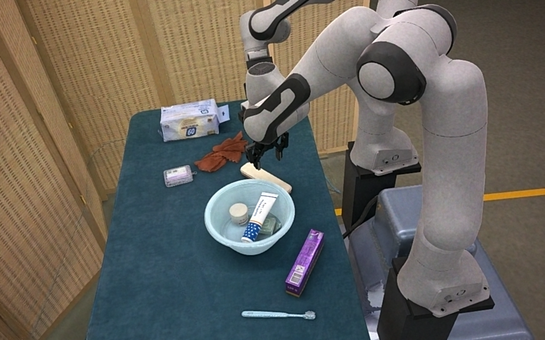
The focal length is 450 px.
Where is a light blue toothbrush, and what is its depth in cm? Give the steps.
Position in the image: (249, 314)
Opposite edges: (241, 315), (314, 315)
Span in the image = 314 - 241 = 73 px
Physical span ~ 18.5 cm
Distance = focal length * physical span / span in the image = 450 * 18.5 / 73 = 114.0 cm
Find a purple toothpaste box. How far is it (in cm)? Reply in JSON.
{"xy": [295, 287], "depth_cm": 113.3}
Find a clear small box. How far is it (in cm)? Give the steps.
Position in the image: (176, 179)
Opposite edges: (164, 179), (195, 171)
Span in the image = sqrt((195 - 164)**2 + (179 - 171)**2) = 32 px
Physical span ~ 10.8 cm
Distance = focal length * physical span / span in the image = 450 * 10.8 / 32 = 151.9 cm
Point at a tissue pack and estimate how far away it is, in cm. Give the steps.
Position in the image: (202, 116)
Opposite edges: (160, 125), (229, 114)
Span in the image = sqrt((229 - 160)**2 + (125 - 114)**2) = 70 px
Physical span ~ 25.4 cm
Distance = focal length * physical span / span in the image = 450 * 25.4 / 70 = 163.3 cm
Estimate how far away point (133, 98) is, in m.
2.139
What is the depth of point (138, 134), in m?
1.706
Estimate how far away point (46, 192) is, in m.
1.715
